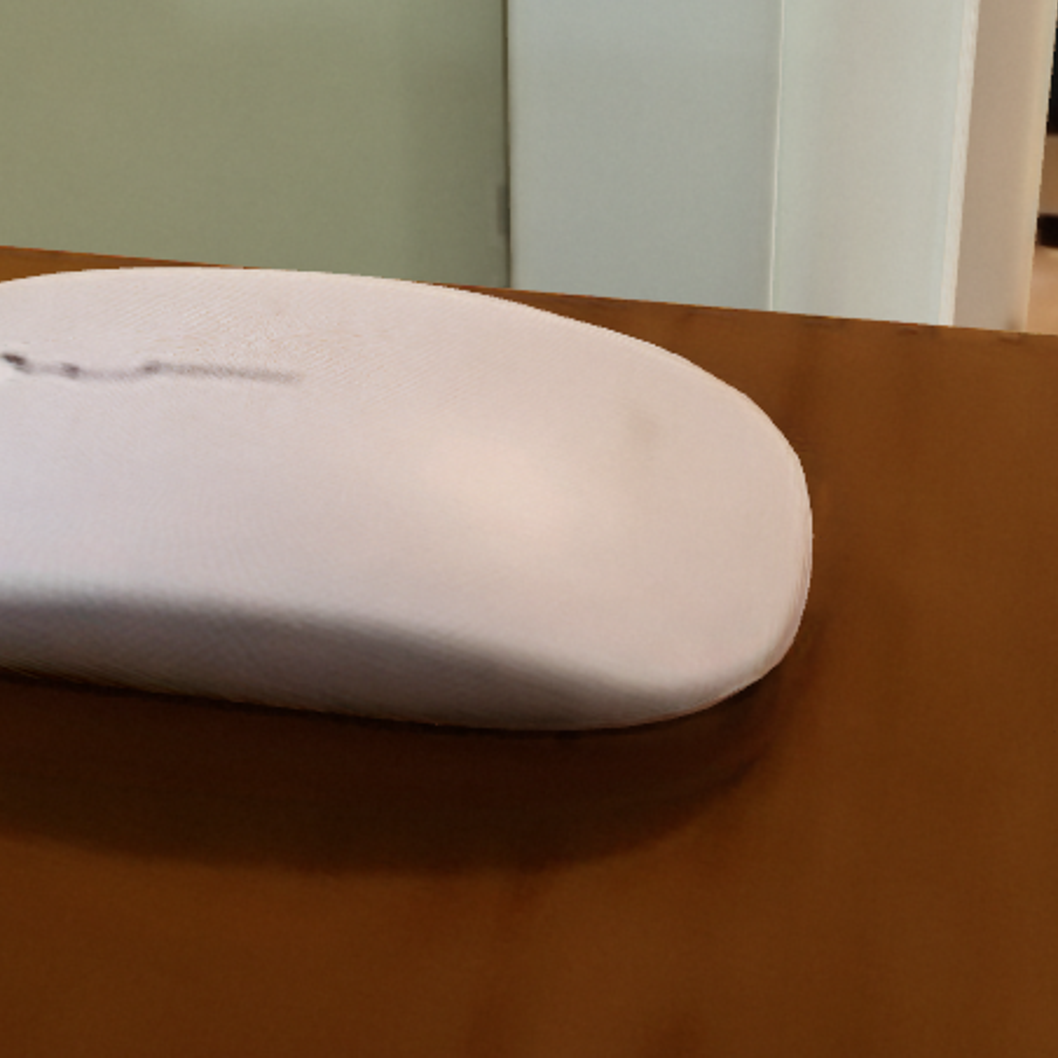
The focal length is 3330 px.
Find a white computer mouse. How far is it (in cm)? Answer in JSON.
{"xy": [612, 530], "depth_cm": 33.3}
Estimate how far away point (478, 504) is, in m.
0.332
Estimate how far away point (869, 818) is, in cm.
33.1
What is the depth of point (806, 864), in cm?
32.6
